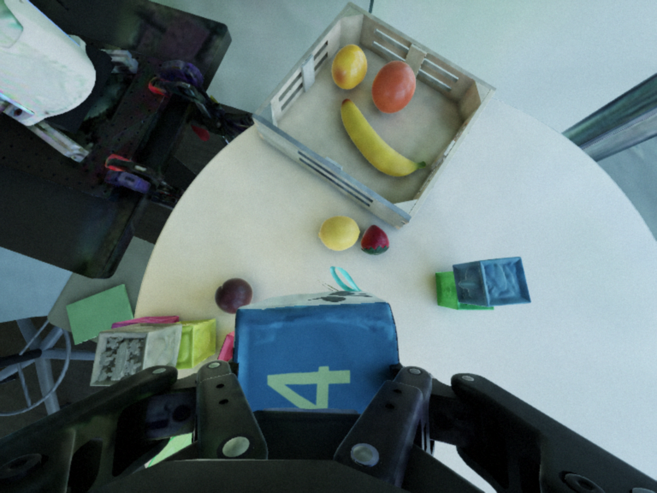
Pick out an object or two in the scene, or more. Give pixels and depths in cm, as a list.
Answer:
- green block (446, 299): 34.3 cm
- yellow orange fruit (351, 63): 36.3 cm
- reddish-orange fruit (399, 83): 34.6 cm
- blue block (493, 278): 26.3 cm

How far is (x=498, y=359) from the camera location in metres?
0.352

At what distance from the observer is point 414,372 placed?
0.089m

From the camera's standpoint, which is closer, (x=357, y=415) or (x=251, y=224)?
(x=357, y=415)

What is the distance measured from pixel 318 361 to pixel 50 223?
59.1 centimetres

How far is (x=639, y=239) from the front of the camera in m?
0.389

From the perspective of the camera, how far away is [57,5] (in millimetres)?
480

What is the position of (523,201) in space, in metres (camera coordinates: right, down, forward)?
(0.352, -0.081, 0.395)

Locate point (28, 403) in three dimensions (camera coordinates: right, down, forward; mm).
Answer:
(-1426, 746, 1042)

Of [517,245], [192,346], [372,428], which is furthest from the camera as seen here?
[517,245]

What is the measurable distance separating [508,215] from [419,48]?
12.93 inches

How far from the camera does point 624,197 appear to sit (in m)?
0.401

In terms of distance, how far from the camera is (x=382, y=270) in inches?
14.54

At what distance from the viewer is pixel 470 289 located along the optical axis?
0.283 meters

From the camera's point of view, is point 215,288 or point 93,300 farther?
point 93,300

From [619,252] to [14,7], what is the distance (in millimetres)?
1017

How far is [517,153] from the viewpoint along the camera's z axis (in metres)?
0.409

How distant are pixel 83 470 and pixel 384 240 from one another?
12.67 inches
